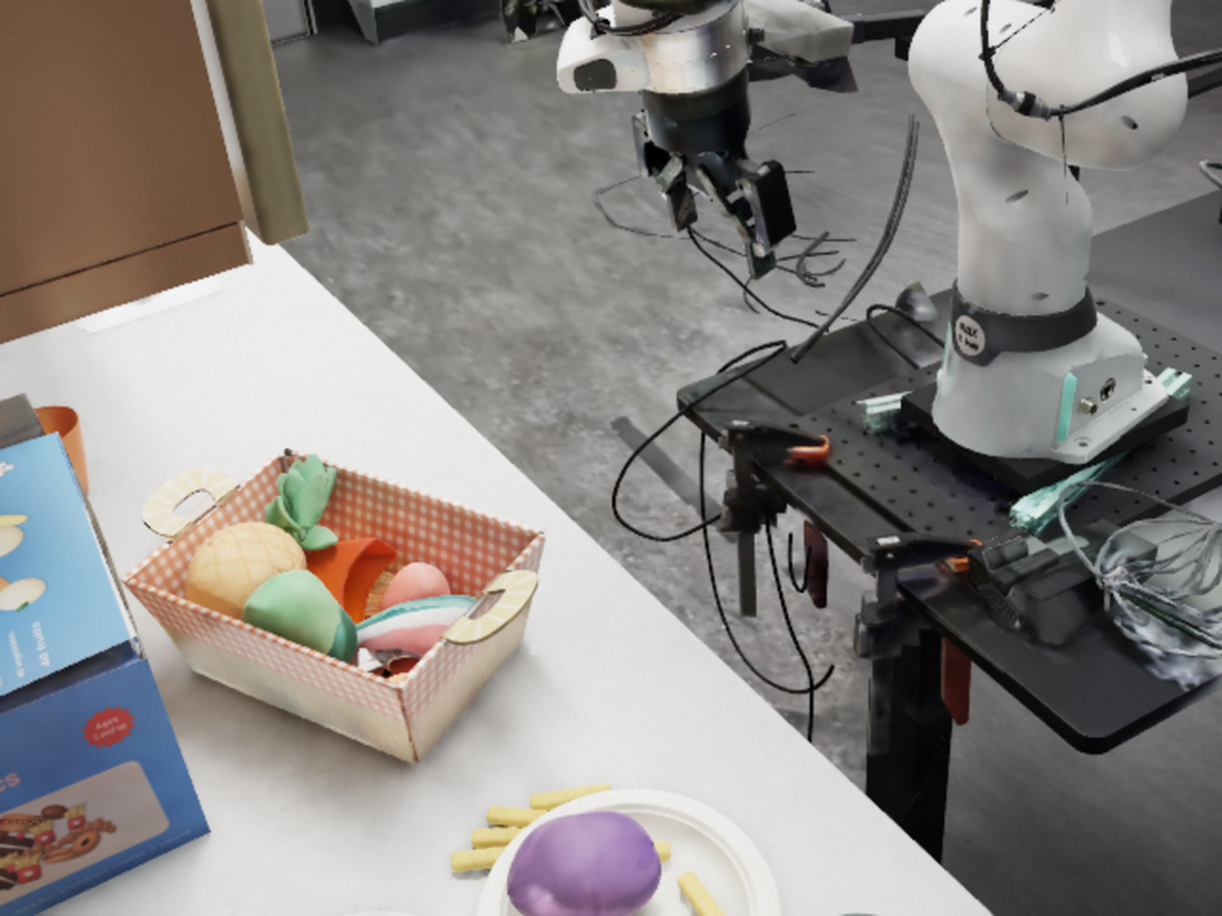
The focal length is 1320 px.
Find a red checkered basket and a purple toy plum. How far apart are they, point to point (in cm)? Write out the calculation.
Red checkered basket: pixel (422, 706), depth ≈ 88.4 cm
Purple toy plum: pixel (555, 858), depth ≈ 76.2 cm
Offset across the image ≈ 10.7 cm
Depth offset = 88.4 − 76.2 = 12.2 cm
Straight-line distance = √(offset across the image² + depth offset²) = √(10.7² + 12.2²) = 16.2 cm
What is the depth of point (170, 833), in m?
0.867
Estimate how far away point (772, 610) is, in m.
2.302
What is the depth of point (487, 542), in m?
0.996
